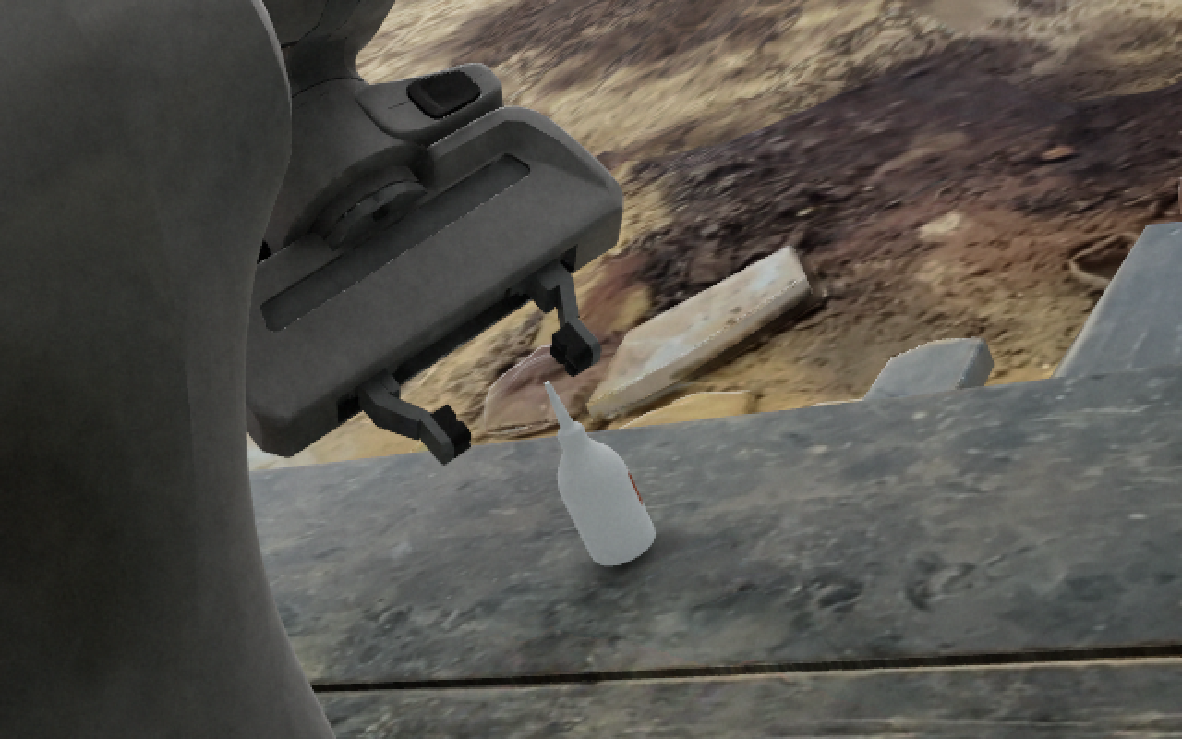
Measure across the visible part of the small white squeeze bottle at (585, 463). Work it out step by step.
True size ≈ 8.6 cm
Edge pixels: (545, 382), (633, 559)
Size in the image = sqrt((633 - 545)^2 + (559 - 382)^2) = 198 px
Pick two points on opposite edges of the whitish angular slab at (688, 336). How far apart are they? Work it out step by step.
True size ≈ 14.7 cm
Edge pixels: (596, 386), (805, 274)
Size in the image = sqrt((805 - 596)^2 + (386 - 274)^2) = 237 px
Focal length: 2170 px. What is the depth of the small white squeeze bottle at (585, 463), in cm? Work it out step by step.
Distance from the camera = focal length * true size / size in the image = 2170 * 8.6 / 198 = 94.3 cm
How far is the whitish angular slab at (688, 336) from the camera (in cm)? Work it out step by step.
Distance from the camera = focal length * true size / size in the image = 2170 * 14.7 / 237 = 134.6 cm
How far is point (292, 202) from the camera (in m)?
0.95
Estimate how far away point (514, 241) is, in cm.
96.9
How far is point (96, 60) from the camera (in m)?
0.43
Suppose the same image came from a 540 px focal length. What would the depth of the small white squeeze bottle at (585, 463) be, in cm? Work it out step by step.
Distance from the camera = focal length * true size / size in the image = 540 * 8.6 / 198 = 23.5 cm
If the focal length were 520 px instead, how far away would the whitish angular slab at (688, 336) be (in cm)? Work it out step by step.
Distance from the camera = focal length * true size / size in the image = 520 * 14.7 / 237 = 32.3 cm
